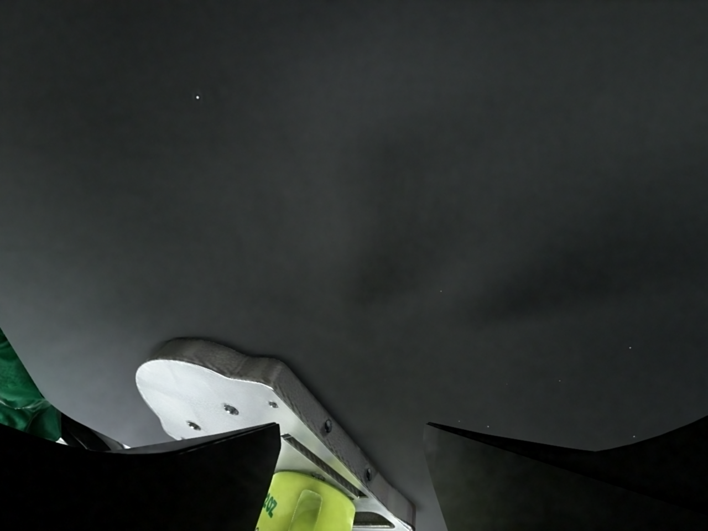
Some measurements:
Input: Looking at the wrist camera feed, what's the up/down separation between the spot at pixel <275, 185> and the gripper's pointing line?
Options: up: 9 centimeters | down: 9 centimeters
Output: up: 9 centimeters
Input: Distance the end effector must still advance to draw level with the spot at pixel <6, 331>?
Options: 30 centimeters | 51 centimeters | 85 centimeters | 18 centimeters
Output: 18 centimeters
Input: How far should the end effector advance along its axis to be level with the spot at pixel <275, 185>?
Options: 5 centimeters | 3 centimeters | 2 centimeters | 1 centimeter
Output: 5 centimeters
Input: Under 9.7 centimeters from my fingertips to the spot at pixel <634, 99>?
Options: Yes | No
Output: No
Input: How far is the spot at pixel <6, 331> displaced sideways from the gripper fingers?
Options: left: 38 centimeters | right: 38 centimeters
Output: left: 38 centimeters
